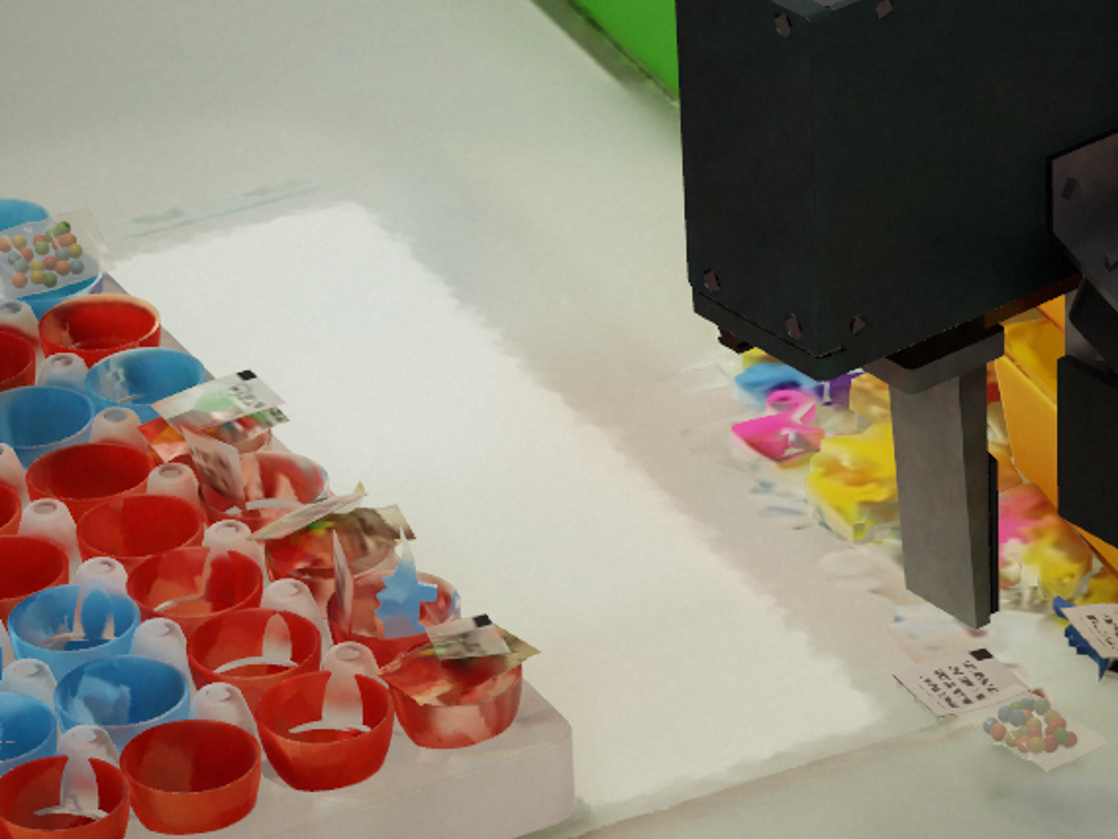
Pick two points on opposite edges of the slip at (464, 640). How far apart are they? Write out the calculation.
Actual size ~ 1.5 cm
Endpoints: (433, 648), (497, 632)
Size in pixels = sqrt((497 - 433)**2 + (648 - 632)**2) = 66 px
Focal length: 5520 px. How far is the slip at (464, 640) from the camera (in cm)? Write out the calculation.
Distance from the camera = focal length * actual size / size in pixels = 5520 * 1.5 / 66 = 125.5 cm
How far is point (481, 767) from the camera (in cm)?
120.2
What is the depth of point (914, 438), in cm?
119.1
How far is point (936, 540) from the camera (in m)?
1.201
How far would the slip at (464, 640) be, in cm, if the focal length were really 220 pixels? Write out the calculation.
Distance from the camera = focal length * actual size / size in pixels = 220 * 1.5 / 66 = 5.0 cm
